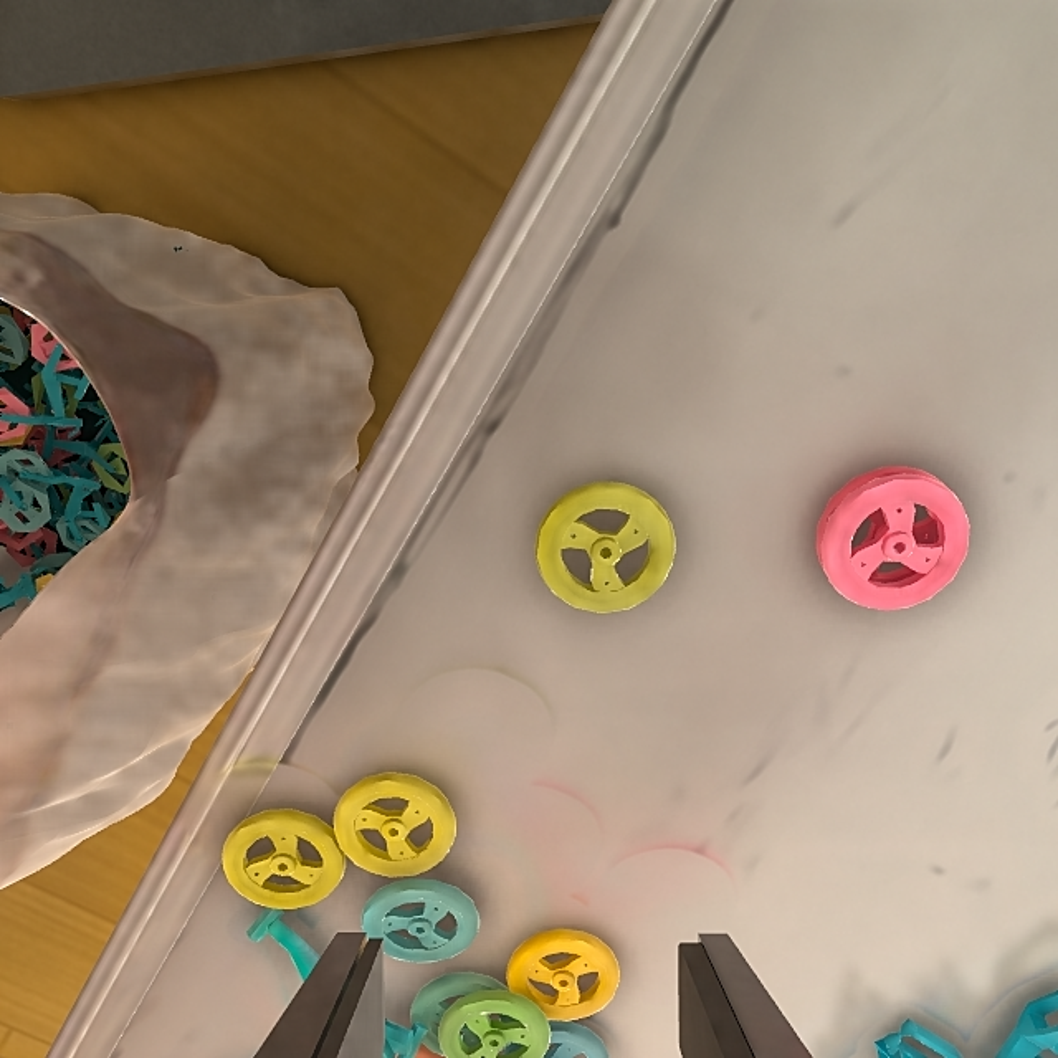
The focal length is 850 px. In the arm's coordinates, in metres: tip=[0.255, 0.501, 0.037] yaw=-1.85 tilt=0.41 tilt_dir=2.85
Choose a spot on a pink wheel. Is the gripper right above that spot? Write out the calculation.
Pink wheel: pixel (876, 495)
Going straight down, the gripper lands at: (532, 663)
Offset right in the picture: about 0.070 m
Offset up in the picture: about 0.045 m
Picture right, in the arm's axes = (cos(yaw), sin(yaw)) = (cos(-1.85), sin(-1.85)) = (-0.276, -0.961)
Picture up, in the arm's axes = (-sin(yaw), cos(yaw)) = (0.961, -0.276)
Move = offset right * picture right + offset up * picture up = 0.070 * (-0.276, -0.961) + 0.045 * (0.961, -0.276) = (0.024, -0.080) m
Goal = tip + move = (0.255, 0.501) + (0.024, -0.080) = (0.279, 0.421) m
Distance to move = sqrt(0.024^2 + (-0.080)^2) = 0.084 m
Lined up (within 0.02 m)? 0.084 >= 0.02, so no
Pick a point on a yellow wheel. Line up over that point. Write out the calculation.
Yellow wheel: pixel (361, 852)
Going straight down, the gripper lands at: (532, 663)
Offset right in the picture: about -0.043 m
Offset up in the picture: about -0.051 m
Picture right, in the arm's axes = (cos(yaw), sin(yaw)) = (cos(-1.85), sin(-1.85)) = (-0.276, -0.961)
Picture up, in the arm's axes = (-sin(yaw), cos(yaw)) = (0.961, -0.276)
Move = offset right * picture right + offset up * picture up = -0.043 * (-0.276, -0.961) + (-0.051) * (0.961, -0.276) = (-0.037, 0.055) m
Goal = tip + move = (0.255, 0.501) + (-0.037, 0.055) = (0.218, 0.556) m
Distance to move = sqrt((-0.037)^2 + 0.055^2) = 0.066 m
Already lined up (within 0.02 m)? 0.066 >= 0.02, so no
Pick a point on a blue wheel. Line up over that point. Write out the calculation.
Blue wheel: pixel (438, 944)
Going straight down, the gripper lands at: (532, 663)
Offset right in the picture: about -0.025 m
Offset up in the picture: about -0.081 m
Picture right, in the arm's axes = (cos(yaw), sin(yaw)) = (cos(-1.85), sin(-1.85)) = (-0.276, -0.961)
Picture up, in the arm's axes = (-sin(yaw), cos(yaw)) = (0.961, -0.276)
Move = offset right * picture right + offset up * picture up = -0.025 * (-0.276, -0.961) + (-0.081) * (0.961, -0.276) = (-0.071, 0.046) m
Goal = tip + move = (0.255, 0.501) + (-0.071, 0.046) = (0.184, 0.547) m
Distance to move = sqrt((-0.071)^2 + 0.046^2) = 0.085 m
Already lined up (within 0.02 m)? 0.085 >= 0.02, so no
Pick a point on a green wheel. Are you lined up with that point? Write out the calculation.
Green wheel: pixel (483, 1025)
Going straight down, the gripper lands at: (532, 663)
Offset right in the picture: about -0.012 m
Offset up in the picture: about -0.106 m
Picture right, in the arm's axes = (cos(yaw), sin(yaw)) = (cos(-1.85), sin(-1.85)) = (-0.276, -0.961)
Picture up, in the arm's axes = (-sin(yaw), cos(yaw)) = (0.961, -0.276)
Move = offset right * picture right + offset up * picture up = -0.012 * (-0.276, -0.961) + (-0.106) * (0.961, -0.276) = (-0.099, 0.041) m
Goal = tip + move = (0.255, 0.501) + (-0.099, 0.041) = (0.156, 0.542) m
Distance to move = sqrt((-0.099)^2 + 0.041^2) = 0.107 m
Lined up (within 0.02 m)? 0.107 >= 0.02, so no
